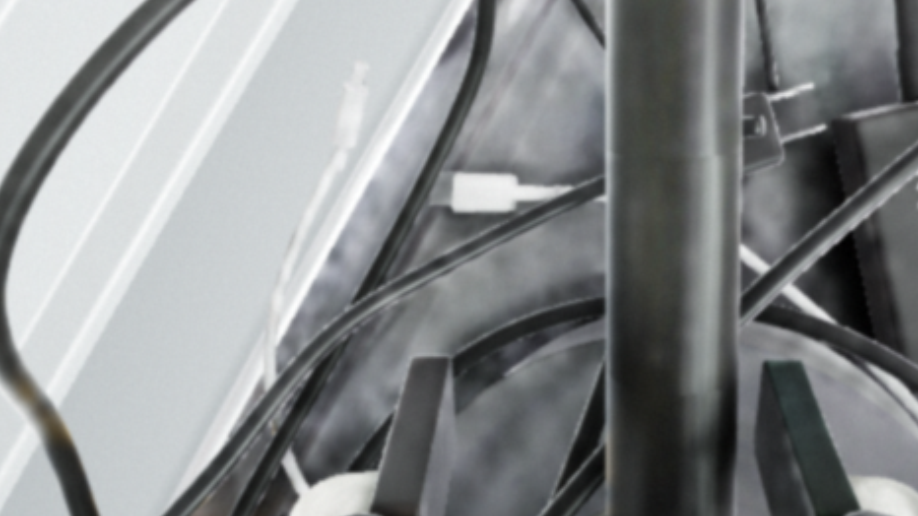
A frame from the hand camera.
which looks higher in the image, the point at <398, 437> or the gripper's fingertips the gripper's fingertips
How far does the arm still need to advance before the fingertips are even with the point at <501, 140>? 4.7 in
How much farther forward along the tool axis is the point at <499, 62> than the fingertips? 5.3 in
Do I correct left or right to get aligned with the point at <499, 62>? left
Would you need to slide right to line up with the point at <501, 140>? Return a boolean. false
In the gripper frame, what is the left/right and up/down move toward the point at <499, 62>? left: 1.1 in, up: 0.7 in
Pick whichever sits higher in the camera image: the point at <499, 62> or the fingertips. the point at <499, 62>
